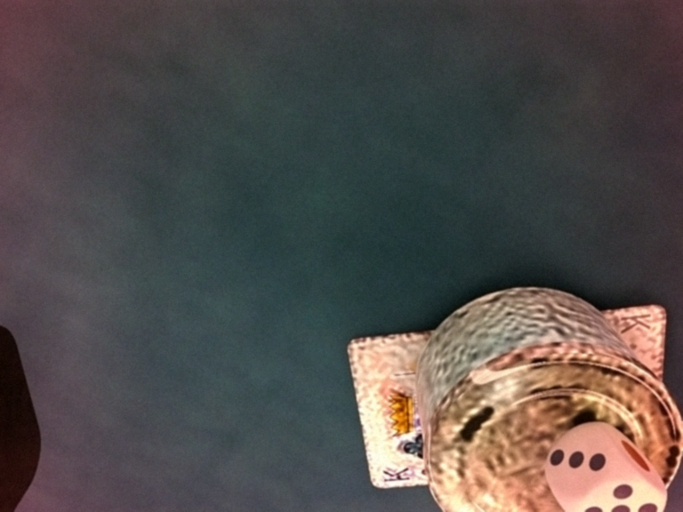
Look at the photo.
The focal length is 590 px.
point (611, 344) distance along gripper axis (cm) ... 4.9
point (462, 265) separation from fingertips (cm) ... 8.7
jaw tips to point (106, 205) forward along the tool axis (cm) ... 8.0
point (611, 344) L/R of the gripper ... right
lateral gap from the fingertips to point (106, 205) (cm; use signs: + is left) ... +6.5
